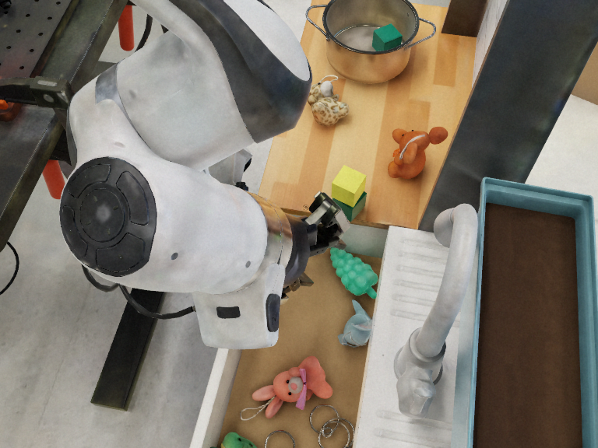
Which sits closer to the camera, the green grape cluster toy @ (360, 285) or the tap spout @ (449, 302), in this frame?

tap spout

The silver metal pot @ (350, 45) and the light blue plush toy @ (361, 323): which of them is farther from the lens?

silver metal pot

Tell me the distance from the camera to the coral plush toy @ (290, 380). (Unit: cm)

65.1

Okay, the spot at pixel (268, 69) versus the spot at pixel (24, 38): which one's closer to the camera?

spot at pixel (268, 69)

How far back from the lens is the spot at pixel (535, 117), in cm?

48.2

